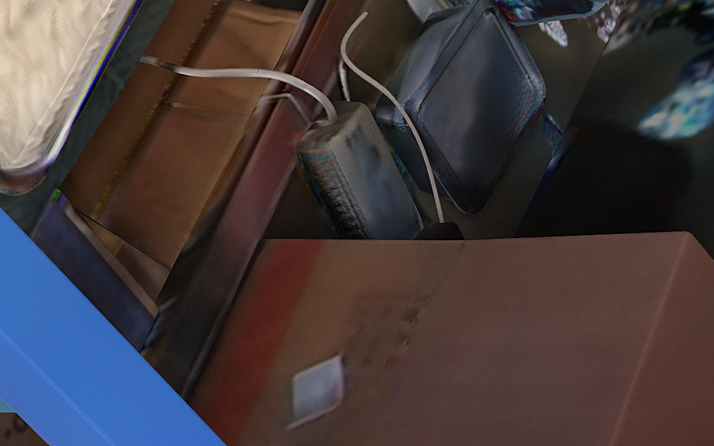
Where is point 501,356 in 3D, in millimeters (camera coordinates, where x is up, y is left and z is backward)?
(-77, -83, -1311)

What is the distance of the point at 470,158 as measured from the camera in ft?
5.24

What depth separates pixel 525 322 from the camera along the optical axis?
131.7cm

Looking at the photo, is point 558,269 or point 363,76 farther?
point 363,76

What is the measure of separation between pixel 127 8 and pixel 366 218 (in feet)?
0.79

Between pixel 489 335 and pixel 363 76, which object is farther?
pixel 363 76

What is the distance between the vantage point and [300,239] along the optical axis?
1.48 metres

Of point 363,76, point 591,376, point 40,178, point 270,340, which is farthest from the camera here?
point 363,76

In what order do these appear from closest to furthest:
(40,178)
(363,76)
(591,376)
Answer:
(591,376), (40,178), (363,76)

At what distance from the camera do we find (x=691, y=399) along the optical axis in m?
1.28

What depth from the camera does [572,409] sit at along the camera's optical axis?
1253 mm

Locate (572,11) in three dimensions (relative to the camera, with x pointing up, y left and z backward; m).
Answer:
(0.145, -0.147, -1.562)

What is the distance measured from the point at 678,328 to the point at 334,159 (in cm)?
32.9

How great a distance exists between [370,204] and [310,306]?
13.1 centimetres

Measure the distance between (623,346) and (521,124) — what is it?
406mm

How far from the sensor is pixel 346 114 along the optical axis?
5.025 feet

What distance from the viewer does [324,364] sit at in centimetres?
139.4

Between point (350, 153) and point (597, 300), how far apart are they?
0.935 ft

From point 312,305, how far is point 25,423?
194mm

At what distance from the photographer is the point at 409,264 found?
1405 mm

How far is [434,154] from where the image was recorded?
61.69 inches

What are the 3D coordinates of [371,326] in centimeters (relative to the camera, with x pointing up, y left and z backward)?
(-6.3, -0.9, -139.1)

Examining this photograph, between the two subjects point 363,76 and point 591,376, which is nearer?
point 591,376
